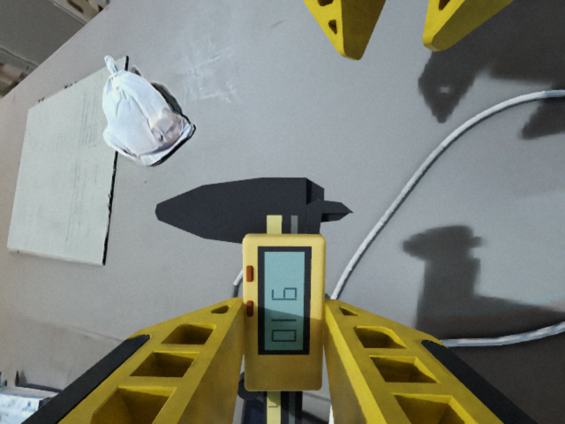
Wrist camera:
Judging by eye, the thin flat sheet at column 80, row 179 is 15.6 in from the camera.
From the viewpoint of this photo, the white charging cable at column 373, row 233 is 7.1 in away.
The camera depth at the white plastic bag at column 144, row 106 is 11.6 in.
Seen from the camera, the yellow digital caliper at column 285, row 287 lies at a depth of 3.2 in.
From the viewpoint of this photo, the point at column 357, row 342 is 2.3 in away.
The picture puts the point at column 332, row 355 at a depth of 2.9 in.
The distance from the camera to the point at column 97, row 140 is 15.2 in.
